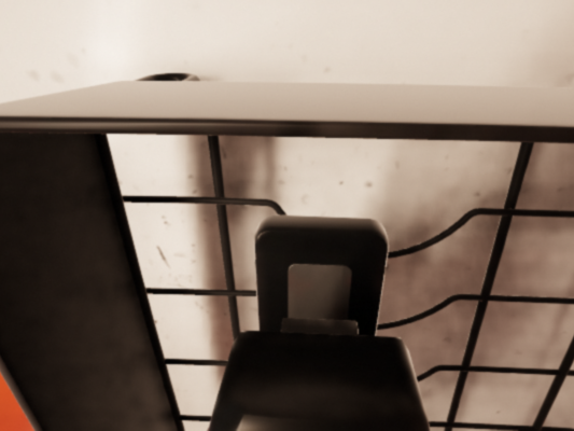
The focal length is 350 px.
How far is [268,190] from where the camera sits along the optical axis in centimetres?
13.6

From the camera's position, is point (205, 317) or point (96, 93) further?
point (205, 317)

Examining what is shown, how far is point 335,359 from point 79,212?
81 millimetres

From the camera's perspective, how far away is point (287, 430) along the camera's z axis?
3.9cm

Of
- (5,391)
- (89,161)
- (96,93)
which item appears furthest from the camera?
(5,391)

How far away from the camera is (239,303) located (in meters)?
0.164

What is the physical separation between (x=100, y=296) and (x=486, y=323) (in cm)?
15.6

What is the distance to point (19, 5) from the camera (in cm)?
11.6

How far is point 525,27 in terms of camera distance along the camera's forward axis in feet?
0.339

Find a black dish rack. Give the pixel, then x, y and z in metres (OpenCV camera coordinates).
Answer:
[87,355], at (-0.055, 0.039, 0.101)

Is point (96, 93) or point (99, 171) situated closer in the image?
point (96, 93)

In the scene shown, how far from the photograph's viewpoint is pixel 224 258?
120 mm

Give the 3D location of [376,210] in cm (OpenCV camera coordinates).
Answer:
(3.5, -0.2, 13.6)

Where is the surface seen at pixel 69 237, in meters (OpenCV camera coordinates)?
(-0.055, 0.006, 0.093)

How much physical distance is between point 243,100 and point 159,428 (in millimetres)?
143

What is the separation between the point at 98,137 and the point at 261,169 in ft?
0.176

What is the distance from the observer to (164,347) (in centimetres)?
18.1

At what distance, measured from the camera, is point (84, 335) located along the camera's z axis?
0.100 m
